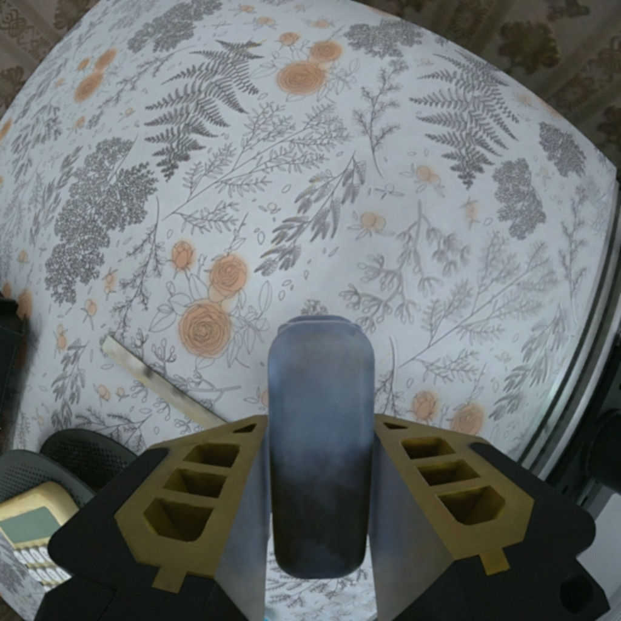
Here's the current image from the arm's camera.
Which is nearer to us in this shot, the beige wooden stick at pixel [147, 378] or the blue rounded block at pixel [334, 488]? The blue rounded block.
Tell me the distance from the viewpoint to the spot at pixel [421, 223]. Roughly is fine. Around 21 cm.
What's the range from the camera to the spot at pixel [218, 126]? Roughly is fine. Around 22 cm.
How much distance separates the camera from the spot at pixel [22, 276]? Roughly is fine. Around 22 cm.
Distance, the beige wooden stick at pixel [147, 378] to the blue rounded block at pixel [334, 488]? Roughly is fine. Around 19 cm.
